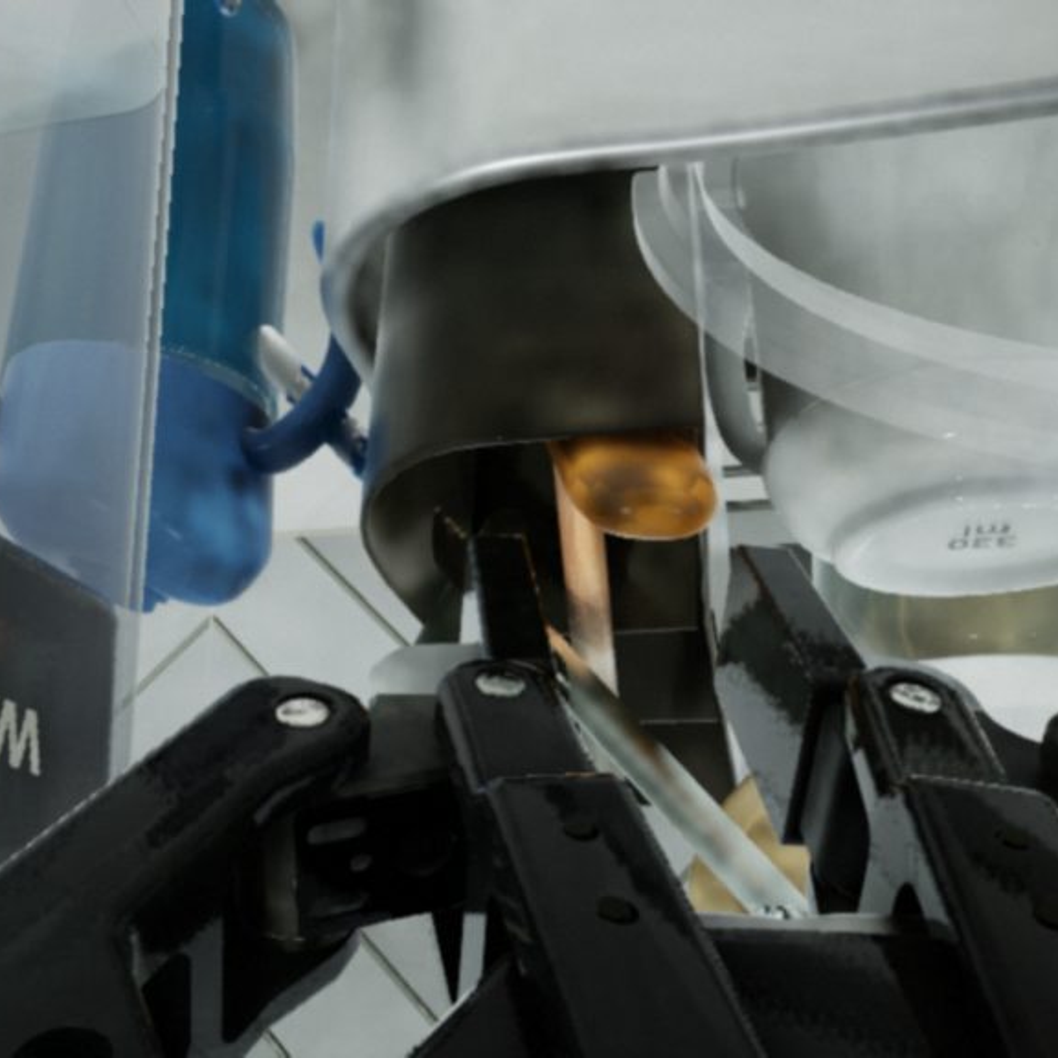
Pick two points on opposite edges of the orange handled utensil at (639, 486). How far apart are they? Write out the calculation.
Physical size ≈ 1.9 cm
Edge pixels: (567, 493), (714, 480)
Size in the image = √((714 − 567)² + (493 − 480)²) = 148 px
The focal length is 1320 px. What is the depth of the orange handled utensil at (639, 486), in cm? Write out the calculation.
Depth = focal length × physical size ÷ size in the image = 1320 × 1.9 ÷ 148 = 16.9 cm
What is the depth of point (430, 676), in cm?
13.7
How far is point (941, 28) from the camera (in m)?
0.174
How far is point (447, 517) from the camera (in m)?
0.267
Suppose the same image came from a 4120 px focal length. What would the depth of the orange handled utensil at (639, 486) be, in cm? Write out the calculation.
Depth = focal length × physical size ÷ size in the image = 4120 × 1.9 ÷ 148 = 52.9 cm
